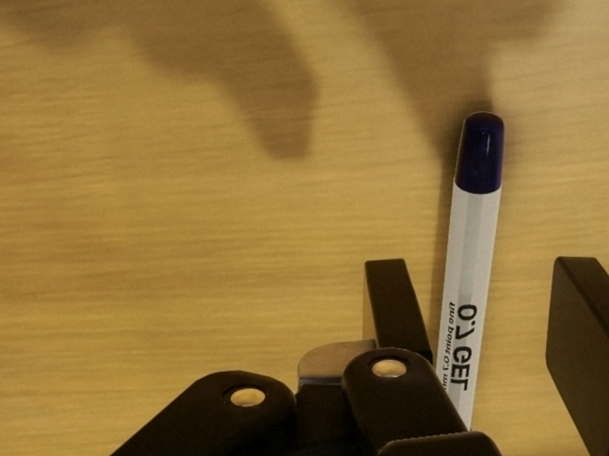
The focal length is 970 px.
Euclidean the white pen near (479, 204)–the spot at pixel (600, 372) - 0.06 m
Euclidean the spot at pixel (594, 171)–the spot at pixel (596, 269) - 0.05 m
Euclidean the spot at pixel (533, 70)–the spot at pixel (409, 407) - 0.10 m
Euclidean the spot at pixel (441, 442)–the spot at pixel (383, 106) - 0.10 m
